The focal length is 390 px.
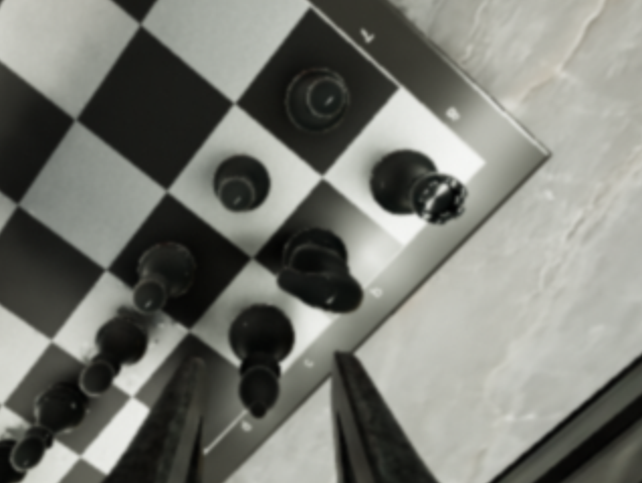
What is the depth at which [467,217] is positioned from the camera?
120mm

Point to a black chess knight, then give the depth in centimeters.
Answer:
(319, 249), 10.4 centimeters

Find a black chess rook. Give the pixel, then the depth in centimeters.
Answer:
(424,192), 8.6 centimeters

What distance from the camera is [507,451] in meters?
0.169

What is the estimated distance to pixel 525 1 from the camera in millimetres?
120

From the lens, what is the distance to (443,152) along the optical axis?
0.113 meters

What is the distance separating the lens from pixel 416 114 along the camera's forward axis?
0.356 ft

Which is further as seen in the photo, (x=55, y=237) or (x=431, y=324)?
(x=431, y=324)

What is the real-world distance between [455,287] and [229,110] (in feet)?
0.322

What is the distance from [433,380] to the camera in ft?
0.514

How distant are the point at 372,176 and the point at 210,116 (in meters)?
0.047

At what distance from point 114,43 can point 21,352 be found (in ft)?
0.332

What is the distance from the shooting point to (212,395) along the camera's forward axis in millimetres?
128

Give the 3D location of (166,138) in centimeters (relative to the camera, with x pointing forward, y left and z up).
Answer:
(10.1, 4.4, 2.9)

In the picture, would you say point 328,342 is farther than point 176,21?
Yes

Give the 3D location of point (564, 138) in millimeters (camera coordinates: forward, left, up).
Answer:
(135, -75, 34)

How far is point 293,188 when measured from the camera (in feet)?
0.362

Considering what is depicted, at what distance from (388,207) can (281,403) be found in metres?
0.073

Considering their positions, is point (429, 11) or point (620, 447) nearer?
point (429, 11)
